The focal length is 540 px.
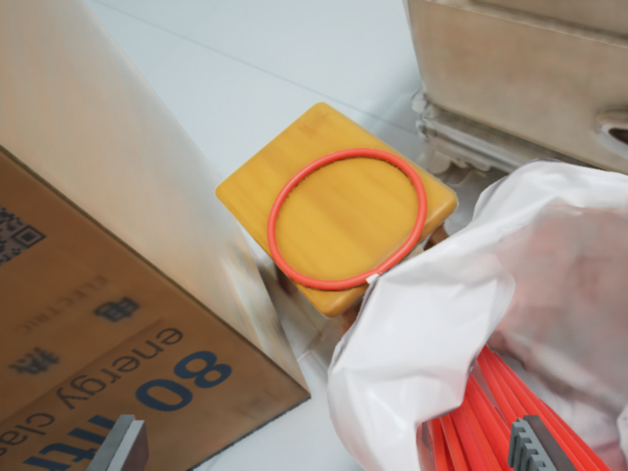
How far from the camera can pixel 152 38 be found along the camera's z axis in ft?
4.48

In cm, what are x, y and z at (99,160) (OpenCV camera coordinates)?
(-17.9, -6.2, 45.2)

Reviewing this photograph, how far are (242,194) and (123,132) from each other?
0.14 m

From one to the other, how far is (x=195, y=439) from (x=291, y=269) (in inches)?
11.27

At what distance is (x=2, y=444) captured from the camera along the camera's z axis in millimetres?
516

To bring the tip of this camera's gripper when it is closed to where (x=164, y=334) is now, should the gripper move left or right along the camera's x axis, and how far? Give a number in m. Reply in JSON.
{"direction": "left", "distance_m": 0.143}

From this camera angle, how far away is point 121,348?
19.47 inches

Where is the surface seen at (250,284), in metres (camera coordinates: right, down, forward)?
(-0.086, 0.066, 0.740)

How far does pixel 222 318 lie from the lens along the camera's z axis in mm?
526

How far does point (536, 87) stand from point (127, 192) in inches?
16.62

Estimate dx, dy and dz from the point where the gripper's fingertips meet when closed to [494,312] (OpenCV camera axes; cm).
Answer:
(12.0, 0.1, 23.3)

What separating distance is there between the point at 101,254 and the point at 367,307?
0.20 m

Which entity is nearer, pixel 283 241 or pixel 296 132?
pixel 283 241

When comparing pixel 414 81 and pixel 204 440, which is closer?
pixel 204 440

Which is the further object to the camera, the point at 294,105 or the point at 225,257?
the point at 294,105

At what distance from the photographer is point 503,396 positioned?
497 mm

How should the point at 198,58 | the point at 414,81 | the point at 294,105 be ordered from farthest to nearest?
the point at 198,58, the point at 294,105, the point at 414,81

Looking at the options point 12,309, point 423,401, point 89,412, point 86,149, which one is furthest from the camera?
point 89,412

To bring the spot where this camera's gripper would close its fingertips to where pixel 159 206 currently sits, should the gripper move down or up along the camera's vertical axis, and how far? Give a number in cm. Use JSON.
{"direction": "up", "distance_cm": 8.0}

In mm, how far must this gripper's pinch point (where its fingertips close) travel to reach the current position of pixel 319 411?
606

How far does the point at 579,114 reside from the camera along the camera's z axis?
55.4 cm

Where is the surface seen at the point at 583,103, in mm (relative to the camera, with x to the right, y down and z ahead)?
(267, -131, 538)

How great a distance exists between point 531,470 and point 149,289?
0.38 meters

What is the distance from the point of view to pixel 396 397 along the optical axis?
34.1 cm

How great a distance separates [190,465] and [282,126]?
60.5 cm

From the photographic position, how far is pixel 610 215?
0.36 metres

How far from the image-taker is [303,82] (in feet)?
3.51
